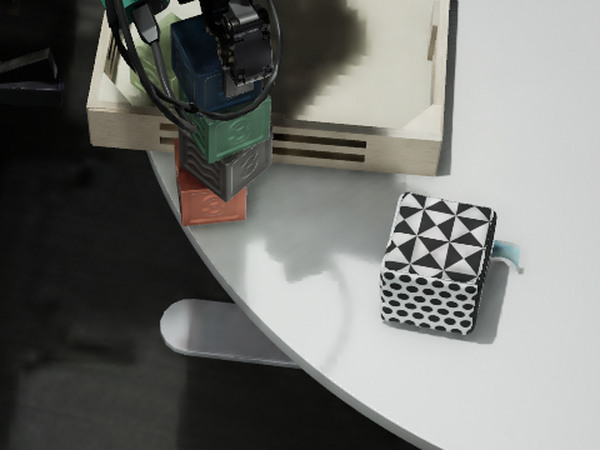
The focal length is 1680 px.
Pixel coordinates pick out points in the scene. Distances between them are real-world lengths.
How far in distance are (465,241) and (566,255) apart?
13.4cm

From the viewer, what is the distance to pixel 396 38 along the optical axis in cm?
149.3

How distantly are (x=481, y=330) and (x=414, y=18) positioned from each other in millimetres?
320

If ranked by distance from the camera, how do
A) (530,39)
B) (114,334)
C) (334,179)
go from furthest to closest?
(114,334)
(530,39)
(334,179)

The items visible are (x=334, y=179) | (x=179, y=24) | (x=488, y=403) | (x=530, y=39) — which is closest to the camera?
(x=179, y=24)

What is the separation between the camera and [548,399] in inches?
51.50

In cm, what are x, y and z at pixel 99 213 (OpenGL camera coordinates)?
(-26.6, 1.6, -222.5)

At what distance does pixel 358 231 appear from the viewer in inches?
54.53

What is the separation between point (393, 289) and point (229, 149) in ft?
0.54

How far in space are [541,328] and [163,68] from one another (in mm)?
466

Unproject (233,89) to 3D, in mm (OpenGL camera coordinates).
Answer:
(-47, 96, -1189)

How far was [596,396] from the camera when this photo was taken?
4.301 ft

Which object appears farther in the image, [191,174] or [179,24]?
[191,174]

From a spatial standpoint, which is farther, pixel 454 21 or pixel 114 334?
pixel 114 334

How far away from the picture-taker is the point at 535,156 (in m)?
1.43

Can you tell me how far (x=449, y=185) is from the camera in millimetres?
1414

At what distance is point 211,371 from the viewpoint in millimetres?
2104

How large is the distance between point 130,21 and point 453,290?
0.37m

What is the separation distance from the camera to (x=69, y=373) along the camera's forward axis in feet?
6.87

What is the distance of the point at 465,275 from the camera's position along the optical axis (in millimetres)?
1267

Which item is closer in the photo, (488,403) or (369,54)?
(488,403)

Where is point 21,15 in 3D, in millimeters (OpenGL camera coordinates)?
(-399, 300, -2402)
